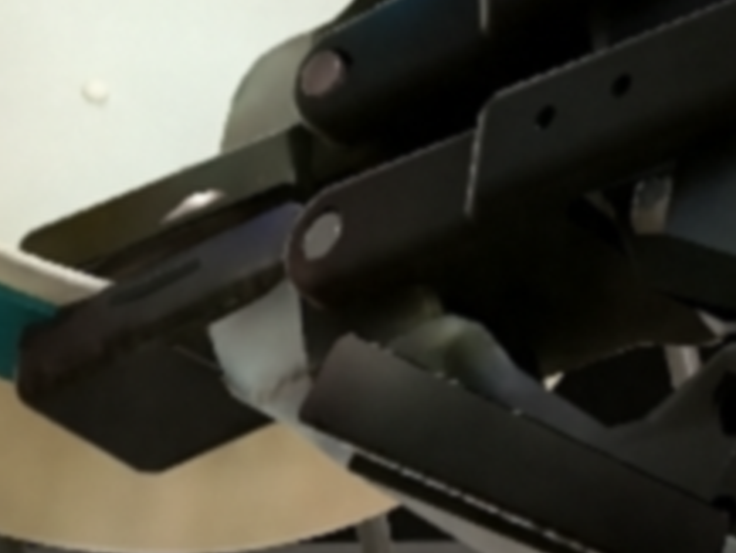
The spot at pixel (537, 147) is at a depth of 0.64 m.
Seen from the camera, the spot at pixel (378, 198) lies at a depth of 0.66 m.
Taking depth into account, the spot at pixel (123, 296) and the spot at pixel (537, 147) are 0.06 m apart.
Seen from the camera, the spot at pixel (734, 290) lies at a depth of 0.63 m.
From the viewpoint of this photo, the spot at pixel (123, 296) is 0.68 m away.
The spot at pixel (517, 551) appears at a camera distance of 0.64 m.
